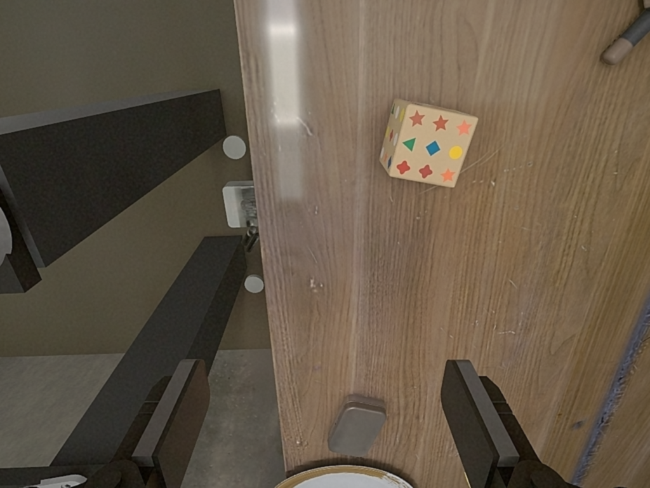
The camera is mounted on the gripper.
| dist the multicoloured puzzle cube located at <437, 136> to the surface at <92, 310> | 1624 mm. |
| nearer the camera, the multicoloured puzzle cube located at <437, 136> or the surface at <174, 474> | The surface at <174, 474>. |
| front-most of the surface at <239, 429>, the surface at <610, 86> | The surface at <610, 86>. |
| viewer distance to the surface at <92, 310> | 1470 mm. |
| 3D distance between the surface at <51, 335> and the surface at <473, 232> | 1796 mm. |
| estimated depth of the surface at <51, 335> | 1524 mm. |
